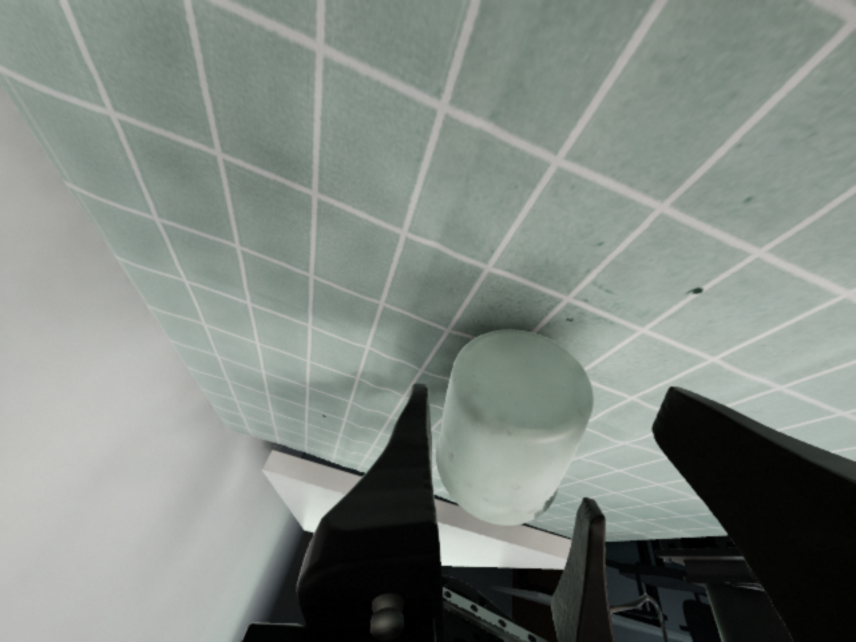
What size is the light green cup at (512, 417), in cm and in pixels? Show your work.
Physical size ≈ 10.2 cm
Edges: (479, 518), (540, 335)
Apparent size = sqrt((540 - 479)^2 + (518 - 335)^2) = 193 px
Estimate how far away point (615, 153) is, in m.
0.091
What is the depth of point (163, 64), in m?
0.100
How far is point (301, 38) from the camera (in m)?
0.088
